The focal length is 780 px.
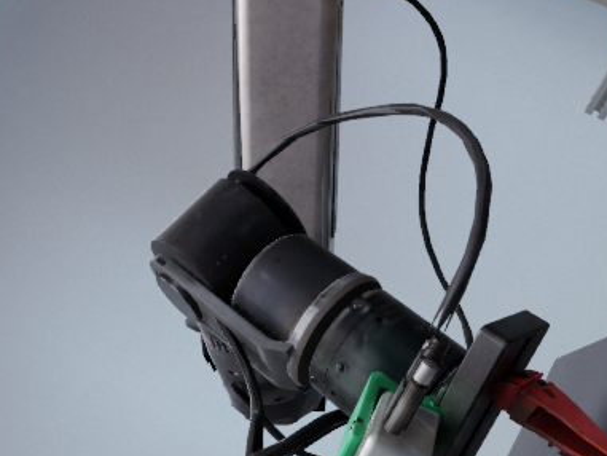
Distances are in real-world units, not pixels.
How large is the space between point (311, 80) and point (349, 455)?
1.218 ft

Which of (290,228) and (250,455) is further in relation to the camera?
(290,228)

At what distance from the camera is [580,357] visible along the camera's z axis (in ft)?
3.416

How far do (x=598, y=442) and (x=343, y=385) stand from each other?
10.9cm

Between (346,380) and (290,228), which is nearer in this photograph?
(346,380)

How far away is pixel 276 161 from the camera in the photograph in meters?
0.613

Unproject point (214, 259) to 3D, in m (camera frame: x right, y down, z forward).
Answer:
(-0.043, 0.015, 0.382)

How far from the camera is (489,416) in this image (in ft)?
1.102

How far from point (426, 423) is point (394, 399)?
0.019 meters

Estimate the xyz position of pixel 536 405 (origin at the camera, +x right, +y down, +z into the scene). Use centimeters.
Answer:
(9.4, 7.2, 30.8)

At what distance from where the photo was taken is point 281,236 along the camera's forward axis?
0.398m

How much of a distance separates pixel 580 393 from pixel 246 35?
0.613m

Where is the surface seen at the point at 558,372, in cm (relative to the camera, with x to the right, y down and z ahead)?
(38.6, 21.8, 115.3)

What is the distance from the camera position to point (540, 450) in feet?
3.222

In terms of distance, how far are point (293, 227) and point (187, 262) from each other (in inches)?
2.42

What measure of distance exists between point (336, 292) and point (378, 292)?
22 mm

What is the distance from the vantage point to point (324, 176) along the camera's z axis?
613 mm

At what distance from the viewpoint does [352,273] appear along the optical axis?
37.0 centimetres

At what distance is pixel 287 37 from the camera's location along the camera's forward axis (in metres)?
0.589

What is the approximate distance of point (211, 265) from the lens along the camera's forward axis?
0.381 meters
